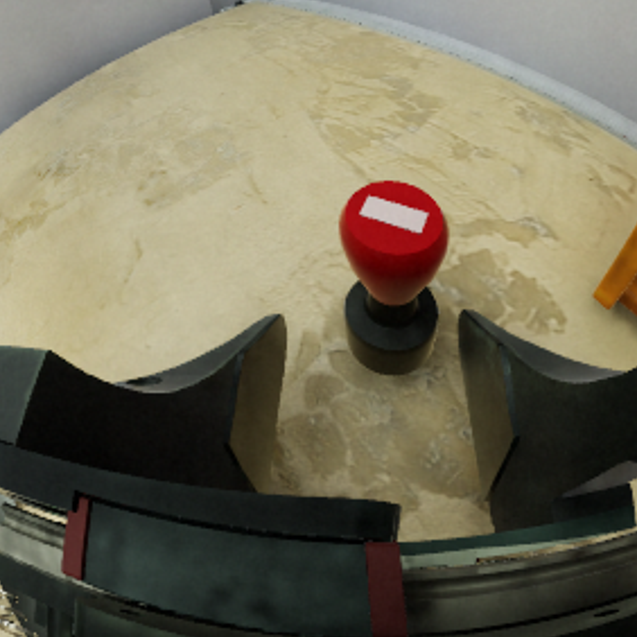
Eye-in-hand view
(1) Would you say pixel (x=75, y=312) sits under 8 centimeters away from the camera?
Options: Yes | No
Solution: No
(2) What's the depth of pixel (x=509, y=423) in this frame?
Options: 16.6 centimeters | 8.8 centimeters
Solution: 8.8 centimeters
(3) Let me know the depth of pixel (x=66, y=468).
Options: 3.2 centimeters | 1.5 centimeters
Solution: 3.2 centimeters
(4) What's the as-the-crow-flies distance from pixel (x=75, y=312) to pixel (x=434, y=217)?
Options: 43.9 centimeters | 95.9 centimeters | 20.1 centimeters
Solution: 20.1 centimeters
